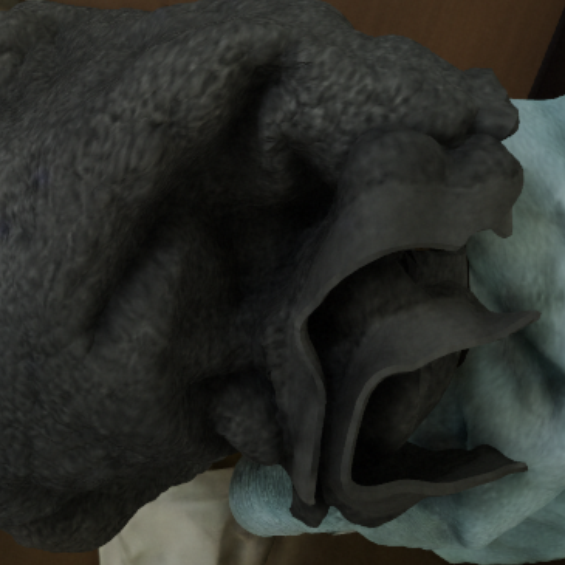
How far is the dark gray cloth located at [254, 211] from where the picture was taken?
About 23.1 cm.
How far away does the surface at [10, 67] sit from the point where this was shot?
About 22.1 cm.
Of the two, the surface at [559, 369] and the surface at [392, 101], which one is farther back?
The surface at [559, 369].
